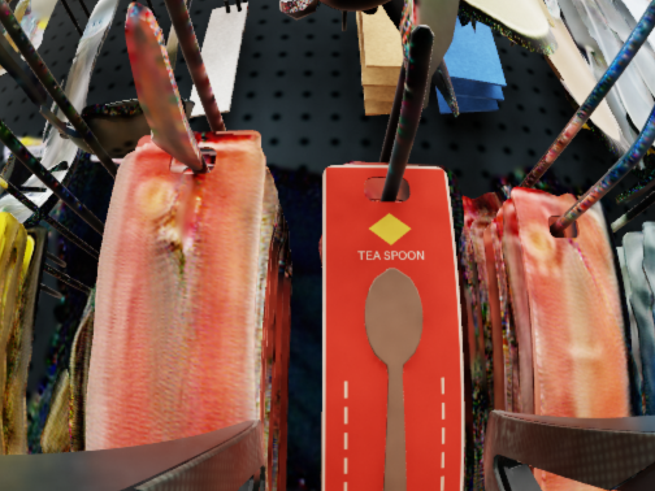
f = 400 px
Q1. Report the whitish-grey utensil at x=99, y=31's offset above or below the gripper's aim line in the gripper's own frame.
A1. 22.7 centimetres up

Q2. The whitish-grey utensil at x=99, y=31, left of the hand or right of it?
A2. left

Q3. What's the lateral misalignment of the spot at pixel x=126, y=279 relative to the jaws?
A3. 7.1 centimetres left

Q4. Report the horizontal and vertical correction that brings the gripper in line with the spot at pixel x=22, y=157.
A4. 12.7 centimetres left, 7.6 centimetres up

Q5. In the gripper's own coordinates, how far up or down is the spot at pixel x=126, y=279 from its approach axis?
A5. 3.4 centimetres up

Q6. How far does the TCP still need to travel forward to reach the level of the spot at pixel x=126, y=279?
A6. 2.9 centimetres

